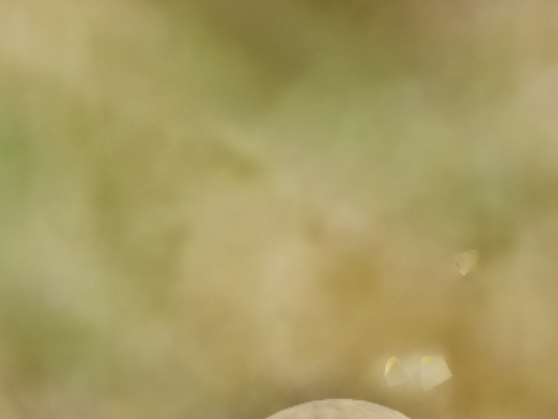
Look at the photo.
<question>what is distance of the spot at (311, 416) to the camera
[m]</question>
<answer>Around 0.08 metres.</answer>
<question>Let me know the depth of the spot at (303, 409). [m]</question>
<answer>Around 0.08 metres.</answer>
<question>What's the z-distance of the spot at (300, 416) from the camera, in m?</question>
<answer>Around 0.08 metres.</answer>
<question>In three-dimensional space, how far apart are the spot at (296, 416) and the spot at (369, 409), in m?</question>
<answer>Around 0.01 metres.</answer>
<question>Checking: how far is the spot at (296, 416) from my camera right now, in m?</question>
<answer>Around 0.08 metres.</answer>
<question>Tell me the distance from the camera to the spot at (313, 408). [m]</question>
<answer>Around 0.08 metres.</answer>
